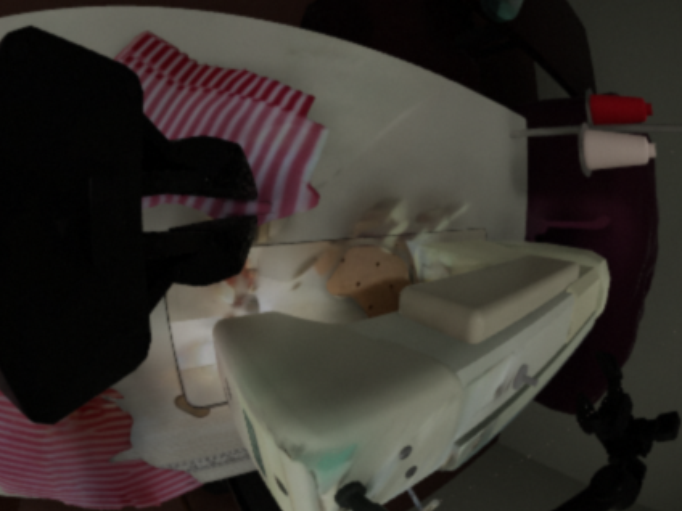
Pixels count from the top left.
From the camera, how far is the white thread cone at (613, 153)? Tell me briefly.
Its depth is about 32.9 centimeters.
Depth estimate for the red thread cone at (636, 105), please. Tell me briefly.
31.9 centimeters or so.
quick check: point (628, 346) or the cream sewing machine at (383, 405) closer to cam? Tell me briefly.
The cream sewing machine at (383, 405) sits closer.
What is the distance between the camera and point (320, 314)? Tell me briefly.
About 36.7 centimeters.
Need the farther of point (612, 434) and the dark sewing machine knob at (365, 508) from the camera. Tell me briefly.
Point (612, 434), I'd say.
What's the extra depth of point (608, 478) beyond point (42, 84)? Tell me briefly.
27.6 centimeters farther.
